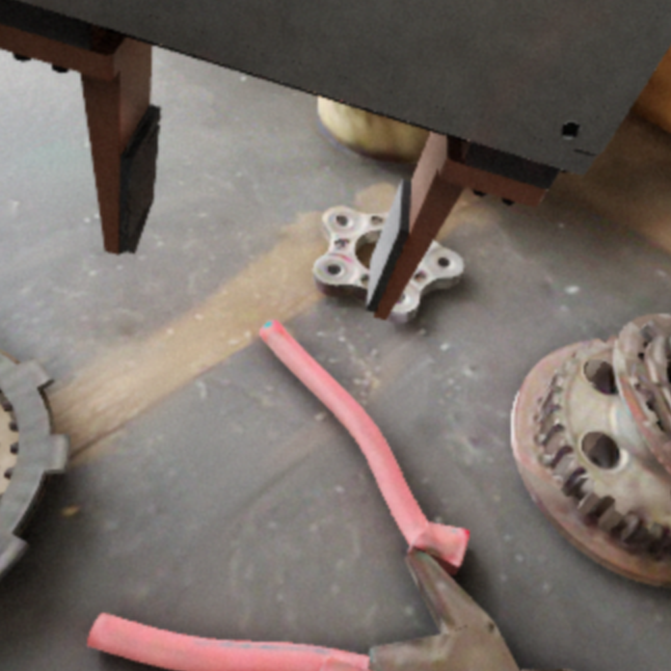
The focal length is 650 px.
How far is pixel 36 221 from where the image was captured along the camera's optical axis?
0.318m

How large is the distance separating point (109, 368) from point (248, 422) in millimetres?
61

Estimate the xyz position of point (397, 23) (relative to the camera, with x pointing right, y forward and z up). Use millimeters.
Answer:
(13, 128, 63)

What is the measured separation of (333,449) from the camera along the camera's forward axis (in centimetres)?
25.3

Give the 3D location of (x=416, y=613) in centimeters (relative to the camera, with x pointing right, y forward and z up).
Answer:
(2.8, 21.8, -9.3)

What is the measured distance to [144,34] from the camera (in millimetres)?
137

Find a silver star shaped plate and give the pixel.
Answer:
[329,281]

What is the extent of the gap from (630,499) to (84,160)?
30.2 cm

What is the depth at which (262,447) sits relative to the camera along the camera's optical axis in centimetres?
25.2

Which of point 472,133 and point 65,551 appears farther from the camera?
point 65,551

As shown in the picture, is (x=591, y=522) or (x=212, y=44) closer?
(x=212, y=44)

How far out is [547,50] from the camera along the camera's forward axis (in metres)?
0.128

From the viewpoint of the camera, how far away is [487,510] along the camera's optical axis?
24.1 cm

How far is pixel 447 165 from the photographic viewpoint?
15.6 centimetres

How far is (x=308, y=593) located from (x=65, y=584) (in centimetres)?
7.7

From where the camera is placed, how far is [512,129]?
14.3 centimetres

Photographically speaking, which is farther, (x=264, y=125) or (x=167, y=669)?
(x=264, y=125)

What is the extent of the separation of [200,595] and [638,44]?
7.91 inches
